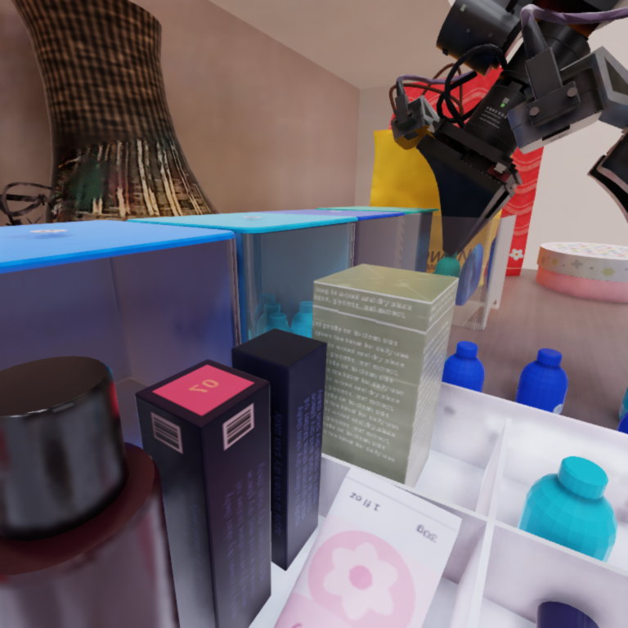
Which is farther away in this picture, the pink white container at pixel (x=392, y=529) or the spot at (x=158, y=405)? Use a full sentence.
From the camera's viewpoint, the farther of the pink white container at pixel (x=392, y=529) and the spot at (x=158, y=405) is the pink white container at pixel (x=392, y=529).
Estimate the extra distance from the camera to the spot at (x=44, y=3) compared with the spot at (x=214, y=602). (in cm) Roughly is fine. Use a full sentence.
Taking the spot at (x=214, y=602) as the reference, the spot at (x=44, y=3) is farther away by 38 centimeters.
How far off is the spot at (x=390, y=346) from whoever took this picture, in cm? Roughly is fine. Use a full sentence.
The distance from the camera to the spot at (x=390, y=346) is 13 centimeters.
Which is the more distant of the spot at (x=384, y=540) and the spot at (x=472, y=491)? Use a full sentence.
Measured from the camera, the farther of the spot at (x=384, y=540) and the spot at (x=472, y=491) is the spot at (x=472, y=491).
What's the camera depth reading for the spot at (x=17, y=199), in cm? Roughly is fine. Use a full sentence.
The camera's distance to the spot at (x=17, y=199) comes out to 47 centimeters.
How far apart are the pink white container at pixel (x=392, y=529) and the spot at (x=44, y=3) in real space, point to point, in cm? Roughly is fine. Use a full sentence.
A straight line from the pink white container at pixel (x=392, y=529) to the spot at (x=44, y=3) would be 71 centimeters long.
